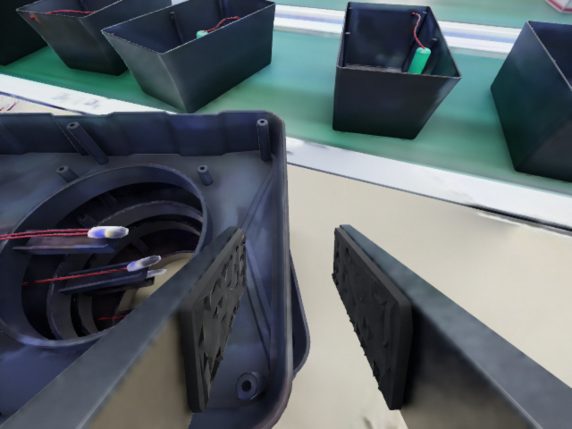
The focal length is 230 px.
**Answer this for the image: point (480, 58) closer to the camera than the speaker case at (172, 63)?
(A) Yes (B) No**
B

**distance camera point (452, 99)
(A) 201 mm (B) 2120 mm (C) 967 mm (D) 441 mm**
D

**Is point (323, 87) set back farther from the camera than point (175, 146)?
(A) No (B) Yes**
B

**What's the as-the-crow-flies distance from the speaker case at (172, 63) to point (480, 58)?
(A) 351 mm (B) 655 mm**
B

